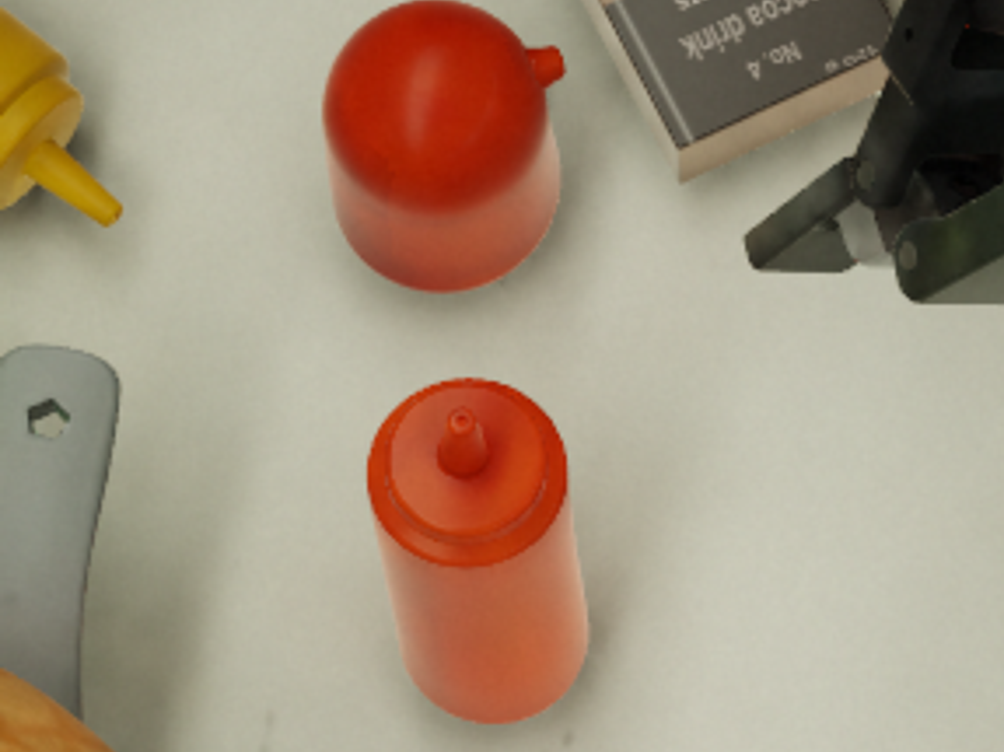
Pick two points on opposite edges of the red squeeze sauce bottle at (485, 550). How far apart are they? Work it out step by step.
Physical span ≈ 3.5 cm
Edges: (382, 564), (575, 538)
Span in pixels = √((575 − 382)² + (564 − 538)²) = 195 px
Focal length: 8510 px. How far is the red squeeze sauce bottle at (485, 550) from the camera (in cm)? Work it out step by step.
Depth = focal length × physical span ÷ span in pixels = 8510 × 3.5 ÷ 195 = 152.7 cm
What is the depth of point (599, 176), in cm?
160.1
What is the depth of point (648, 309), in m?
1.594
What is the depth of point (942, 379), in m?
1.592
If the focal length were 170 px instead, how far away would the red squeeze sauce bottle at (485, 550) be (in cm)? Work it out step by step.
Depth = focal length × physical span ÷ span in pixels = 170 × 3.5 ÷ 195 = 3.1 cm
